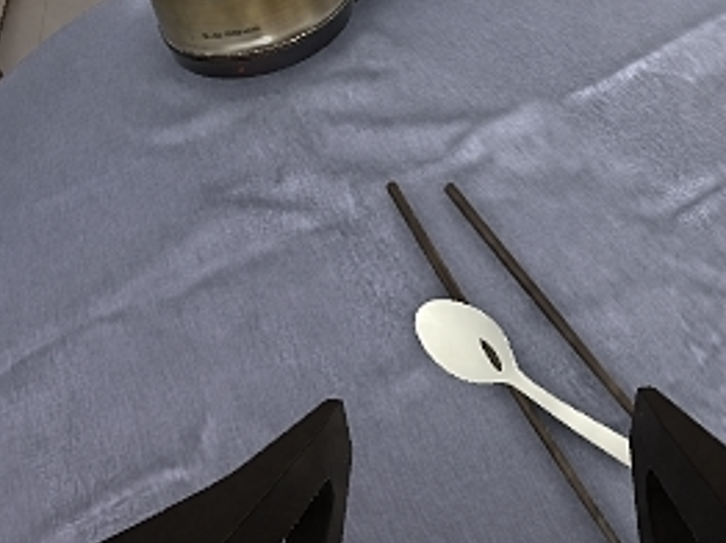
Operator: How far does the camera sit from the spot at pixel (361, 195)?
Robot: 37.5cm
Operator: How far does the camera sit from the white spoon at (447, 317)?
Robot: 31.2cm
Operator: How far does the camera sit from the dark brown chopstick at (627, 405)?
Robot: 27.4cm
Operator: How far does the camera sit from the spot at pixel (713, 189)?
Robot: 33.0cm
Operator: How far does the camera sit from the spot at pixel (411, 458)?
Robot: 29.0cm
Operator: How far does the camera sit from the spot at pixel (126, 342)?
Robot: 35.2cm
